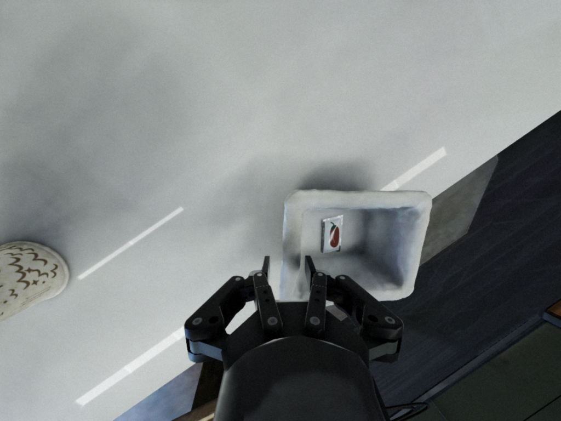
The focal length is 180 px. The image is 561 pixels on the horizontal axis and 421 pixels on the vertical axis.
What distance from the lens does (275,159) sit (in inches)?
10.35

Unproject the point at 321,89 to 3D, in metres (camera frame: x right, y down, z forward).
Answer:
(0.057, -0.169, 0.251)

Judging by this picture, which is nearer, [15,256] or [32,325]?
[15,256]

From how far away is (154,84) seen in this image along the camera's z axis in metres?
0.220

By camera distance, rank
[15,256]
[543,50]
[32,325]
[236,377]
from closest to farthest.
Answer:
[236,377]
[15,256]
[32,325]
[543,50]

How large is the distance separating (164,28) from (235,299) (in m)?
0.310

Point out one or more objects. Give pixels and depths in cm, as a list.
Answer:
- small packet (335, 225): 28.6 cm

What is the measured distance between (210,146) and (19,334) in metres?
0.392

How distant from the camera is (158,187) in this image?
247mm

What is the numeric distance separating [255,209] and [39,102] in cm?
27.7

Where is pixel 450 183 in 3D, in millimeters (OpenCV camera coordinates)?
(303, -48, 321)

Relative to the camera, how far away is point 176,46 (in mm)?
215

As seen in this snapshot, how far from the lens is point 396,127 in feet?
0.923

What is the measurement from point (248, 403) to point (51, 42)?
0.372 meters

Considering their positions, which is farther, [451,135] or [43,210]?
[451,135]

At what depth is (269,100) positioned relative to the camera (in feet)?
0.800

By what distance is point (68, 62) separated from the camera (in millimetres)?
203

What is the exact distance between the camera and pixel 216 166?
0.252 metres
